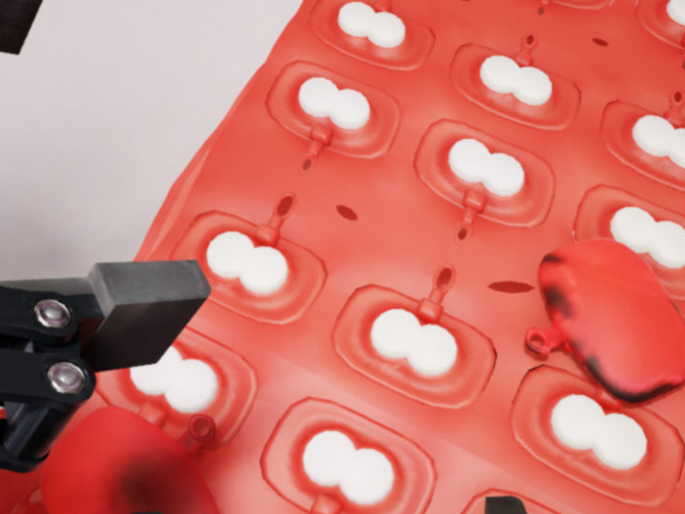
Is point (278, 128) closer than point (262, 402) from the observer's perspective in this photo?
No

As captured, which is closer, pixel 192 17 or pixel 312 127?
pixel 312 127

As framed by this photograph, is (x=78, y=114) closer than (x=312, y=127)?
No

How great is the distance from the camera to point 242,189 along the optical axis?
0.266 metres

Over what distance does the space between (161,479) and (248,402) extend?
0.111 feet

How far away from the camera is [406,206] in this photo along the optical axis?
0.264 meters

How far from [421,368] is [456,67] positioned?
12.3 centimetres

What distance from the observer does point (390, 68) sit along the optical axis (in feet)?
0.957

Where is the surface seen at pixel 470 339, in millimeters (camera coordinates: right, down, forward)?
(39, 25, 241)

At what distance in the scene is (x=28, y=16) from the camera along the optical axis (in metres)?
0.158

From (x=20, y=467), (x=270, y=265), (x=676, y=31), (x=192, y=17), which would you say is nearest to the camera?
(x=20, y=467)

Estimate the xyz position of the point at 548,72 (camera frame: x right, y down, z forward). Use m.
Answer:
(0.078, -0.070, 0.297)

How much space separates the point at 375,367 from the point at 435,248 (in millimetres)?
46

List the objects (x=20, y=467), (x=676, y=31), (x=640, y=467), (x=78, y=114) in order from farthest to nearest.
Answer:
(x=78, y=114), (x=676, y=31), (x=640, y=467), (x=20, y=467)

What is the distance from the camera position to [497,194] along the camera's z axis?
265 millimetres

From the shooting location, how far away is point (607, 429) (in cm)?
22.0

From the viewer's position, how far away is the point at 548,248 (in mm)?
256

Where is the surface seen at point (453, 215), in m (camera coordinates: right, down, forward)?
(0.037, -0.014, 0.264)

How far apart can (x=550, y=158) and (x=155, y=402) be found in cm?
15.4

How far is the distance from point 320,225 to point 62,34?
23.1 centimetres

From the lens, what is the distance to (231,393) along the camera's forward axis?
0.766 feet

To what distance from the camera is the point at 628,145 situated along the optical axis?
10.97 inches

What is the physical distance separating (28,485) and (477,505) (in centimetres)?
12.6
